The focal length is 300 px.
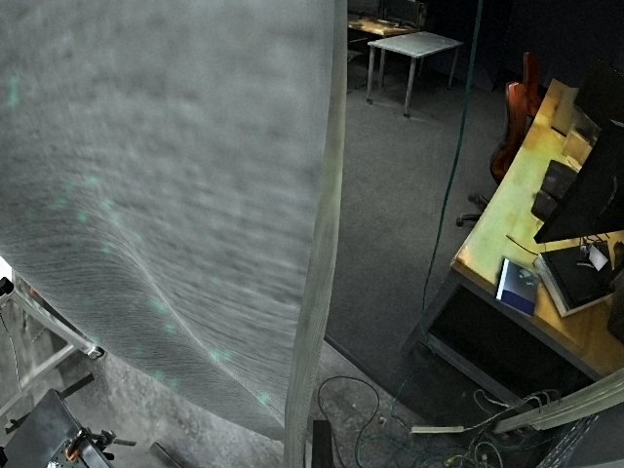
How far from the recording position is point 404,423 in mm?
1190

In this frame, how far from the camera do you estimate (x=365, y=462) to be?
1.083 metres

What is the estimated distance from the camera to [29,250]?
0.295 feet

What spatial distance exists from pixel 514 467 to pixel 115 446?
78.89 inches

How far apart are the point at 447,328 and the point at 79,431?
1.361m

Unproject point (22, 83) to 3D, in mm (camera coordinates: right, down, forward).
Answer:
(-64, -33, 40)

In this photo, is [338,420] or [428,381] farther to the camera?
[428,381]

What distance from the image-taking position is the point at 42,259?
96 millimetres

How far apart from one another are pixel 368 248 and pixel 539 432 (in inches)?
60.62

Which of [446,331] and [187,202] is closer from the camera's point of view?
[187,202]

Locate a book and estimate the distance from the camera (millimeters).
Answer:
(516, 280), 791 millimeters

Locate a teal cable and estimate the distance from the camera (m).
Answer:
(472, 54), 0.329 m

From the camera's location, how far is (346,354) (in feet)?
4.733

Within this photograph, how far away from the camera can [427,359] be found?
4.617ft

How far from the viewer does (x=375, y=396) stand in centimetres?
129.7

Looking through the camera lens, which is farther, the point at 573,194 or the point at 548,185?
the point at 548,185

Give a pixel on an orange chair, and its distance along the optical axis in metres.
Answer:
(503, 155), 1.424 metres

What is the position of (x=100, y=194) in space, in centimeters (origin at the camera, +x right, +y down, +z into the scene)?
(-5.1, -1.0, 6.1)

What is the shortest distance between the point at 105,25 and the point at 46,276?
0.132 m

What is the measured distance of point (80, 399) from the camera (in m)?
1.182
